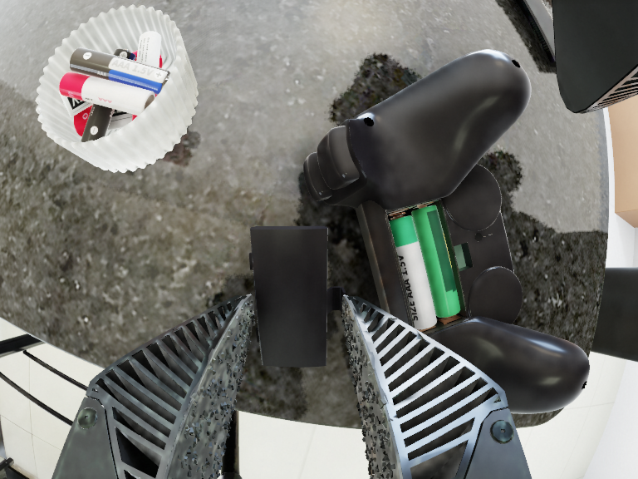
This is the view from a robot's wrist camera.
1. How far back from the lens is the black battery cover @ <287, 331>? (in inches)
about 3.8 inches
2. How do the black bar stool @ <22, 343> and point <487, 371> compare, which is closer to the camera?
point <487, 371>
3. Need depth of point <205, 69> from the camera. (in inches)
about 5.5 inches
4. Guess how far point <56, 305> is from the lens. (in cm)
about 11.9 centimetres
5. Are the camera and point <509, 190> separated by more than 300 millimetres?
no
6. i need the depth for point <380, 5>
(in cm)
about 15.8 centimetres
